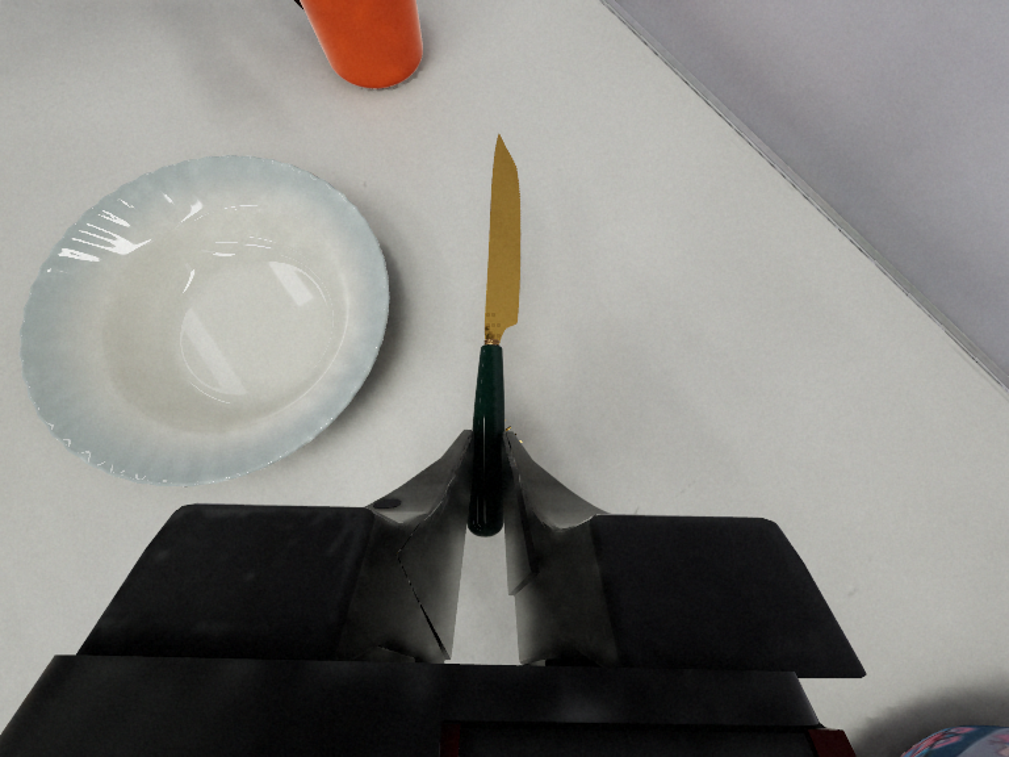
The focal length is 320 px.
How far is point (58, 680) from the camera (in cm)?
2.3
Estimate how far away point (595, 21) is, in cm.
30.4
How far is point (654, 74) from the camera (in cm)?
29.4
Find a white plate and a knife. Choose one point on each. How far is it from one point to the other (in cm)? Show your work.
White plate: pixel (216, 291), depth ≈ 23.4 cm
Knife: pixel (503, 230), depth ≈ 16.6 cm
Gap across the image ≈ 21.0 cm
Depth gap = 23.4 - 16.6 = 6.8 cm
Distance = √(gap across the image² + depth gap²) = √(21.0² + 6.8²) = 22.1 cm
